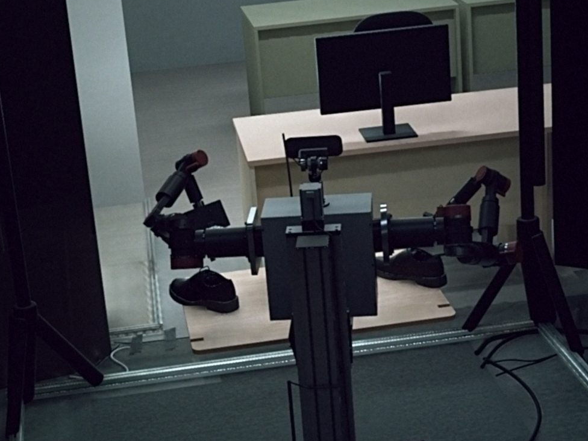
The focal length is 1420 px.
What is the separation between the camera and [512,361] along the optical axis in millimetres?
5566

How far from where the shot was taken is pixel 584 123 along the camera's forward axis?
17.993 ft

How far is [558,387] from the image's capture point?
209.89 inches

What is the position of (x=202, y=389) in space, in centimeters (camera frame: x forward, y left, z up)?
(555.1, 35.6, -65.9)

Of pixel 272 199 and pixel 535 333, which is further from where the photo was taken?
pixel 535 333

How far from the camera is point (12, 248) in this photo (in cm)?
519.3

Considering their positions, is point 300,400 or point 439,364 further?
point 439,364

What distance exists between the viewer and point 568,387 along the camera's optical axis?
5.325 metres

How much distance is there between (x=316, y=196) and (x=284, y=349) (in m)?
2.319

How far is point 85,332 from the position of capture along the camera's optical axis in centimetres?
579.1

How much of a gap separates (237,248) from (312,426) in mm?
518

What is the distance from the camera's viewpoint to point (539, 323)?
18.875 ft

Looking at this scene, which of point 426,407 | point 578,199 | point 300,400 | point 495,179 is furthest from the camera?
point 578,199

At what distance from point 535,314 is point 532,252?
0.322m

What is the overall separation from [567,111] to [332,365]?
2.216 m

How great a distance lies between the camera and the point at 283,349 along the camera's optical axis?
5.848 meters

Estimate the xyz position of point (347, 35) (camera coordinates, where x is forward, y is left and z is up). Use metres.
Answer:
(5.861, -0.222, 0.762)

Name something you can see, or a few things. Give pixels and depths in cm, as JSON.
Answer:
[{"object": "black shoe", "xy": [205, 281], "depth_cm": 442.5}]
